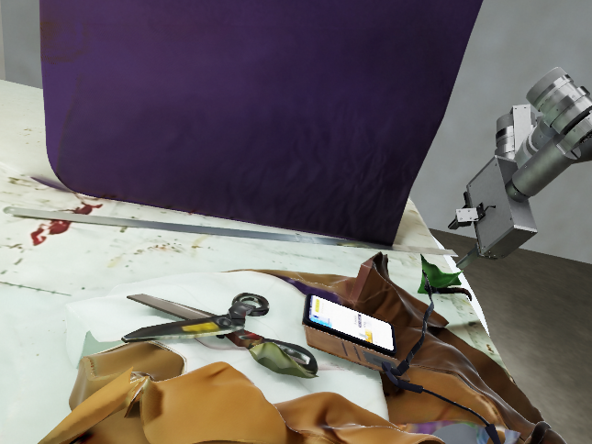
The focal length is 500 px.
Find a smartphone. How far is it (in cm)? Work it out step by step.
Position in the image: (349, 333)
Endpoints: (302, 317), (396, 352)
Apparent span = √((396 - 302)² + (352 - 317)²) = 100 px
Actual span ≈ 16.5 cm
Depth = focal length × actual span / apparent span = 500 × 16.5 / 100 = 82.5 cm
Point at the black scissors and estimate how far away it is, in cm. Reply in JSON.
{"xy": [220, 326], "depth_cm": 65.0}
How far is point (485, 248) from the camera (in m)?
0.834
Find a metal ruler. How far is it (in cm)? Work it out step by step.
Position in the image: (214, 229)
Endpoints: (8, 211), (454, 252)
Apparent span = √((454 - 8)² + (252 - 211)²) = 448 px
Actual span ≈ 102.0 cm
Depth = focal length × actual span / apparent span = 500 × 102.0 / 448 = 113.8 cm
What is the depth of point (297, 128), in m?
1.069
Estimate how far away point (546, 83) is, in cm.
69.1
